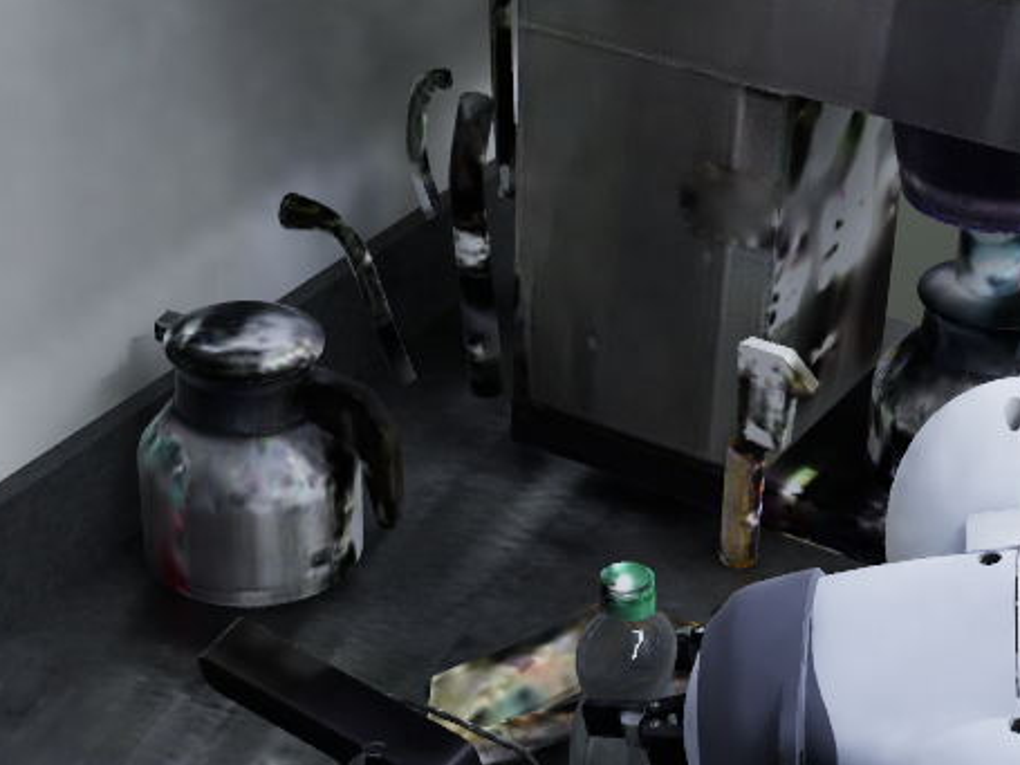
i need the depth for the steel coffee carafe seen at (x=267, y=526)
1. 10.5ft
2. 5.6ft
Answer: 2
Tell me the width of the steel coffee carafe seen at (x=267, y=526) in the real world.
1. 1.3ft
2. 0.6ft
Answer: 2
